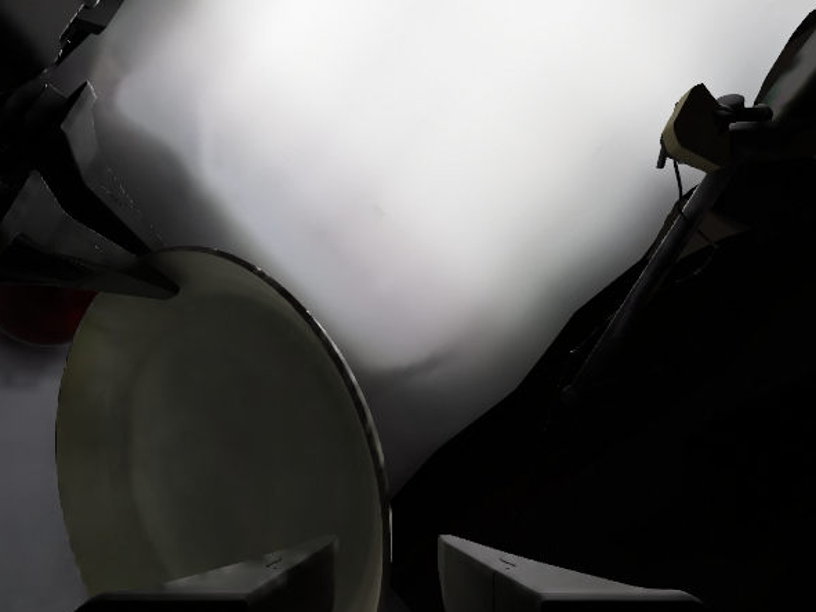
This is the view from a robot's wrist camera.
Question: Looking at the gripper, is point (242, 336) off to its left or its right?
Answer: left

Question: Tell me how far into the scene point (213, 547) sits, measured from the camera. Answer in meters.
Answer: 0.215

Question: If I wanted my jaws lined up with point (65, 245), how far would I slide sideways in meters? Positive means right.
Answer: -0.111

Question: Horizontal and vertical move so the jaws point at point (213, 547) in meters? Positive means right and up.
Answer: [-0.082, -0.039]

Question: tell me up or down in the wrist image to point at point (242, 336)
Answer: up

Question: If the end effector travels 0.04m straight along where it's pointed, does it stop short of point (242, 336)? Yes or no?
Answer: Yes.

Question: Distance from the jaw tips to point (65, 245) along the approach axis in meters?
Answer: 0.021

